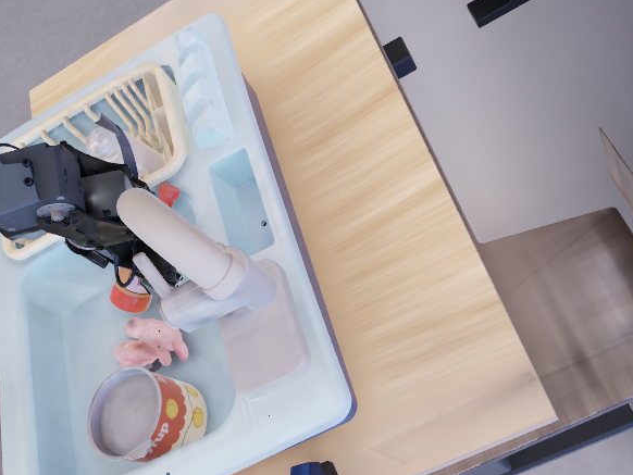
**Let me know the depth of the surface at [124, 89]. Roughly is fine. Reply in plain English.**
Looks like 0.61 m.

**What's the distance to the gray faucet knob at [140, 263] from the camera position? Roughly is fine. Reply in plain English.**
Roughly 0.42 m.

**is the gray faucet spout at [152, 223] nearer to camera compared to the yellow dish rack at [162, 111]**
Yes

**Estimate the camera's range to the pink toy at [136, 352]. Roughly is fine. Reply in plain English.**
Around 0.54 m.

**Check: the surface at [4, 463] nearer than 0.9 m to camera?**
Yes

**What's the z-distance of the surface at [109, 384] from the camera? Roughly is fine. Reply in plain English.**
That's 0.50 m.

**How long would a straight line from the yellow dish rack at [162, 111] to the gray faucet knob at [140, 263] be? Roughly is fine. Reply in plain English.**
It's about 0.20 m.

